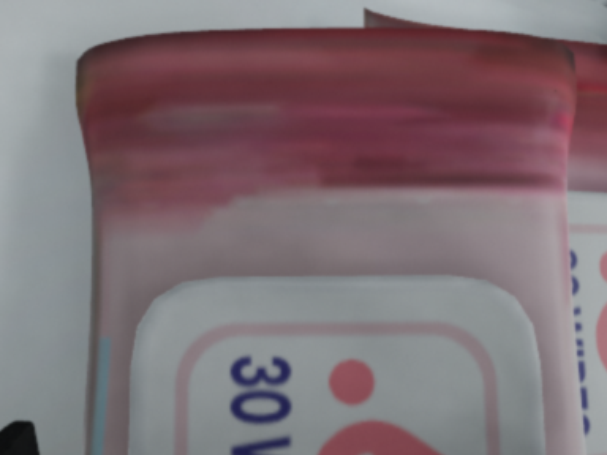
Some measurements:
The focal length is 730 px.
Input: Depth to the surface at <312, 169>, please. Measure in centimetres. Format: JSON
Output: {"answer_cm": 13.1}
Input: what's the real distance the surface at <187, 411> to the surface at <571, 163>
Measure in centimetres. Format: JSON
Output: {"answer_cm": 10.8}
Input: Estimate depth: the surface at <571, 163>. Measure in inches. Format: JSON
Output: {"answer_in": 6.9}
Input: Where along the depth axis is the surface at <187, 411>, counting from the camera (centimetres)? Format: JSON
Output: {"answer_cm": 12.3}
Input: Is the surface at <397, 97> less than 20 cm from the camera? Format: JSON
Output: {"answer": true}
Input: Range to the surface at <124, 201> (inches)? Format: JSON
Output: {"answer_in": 5.2}
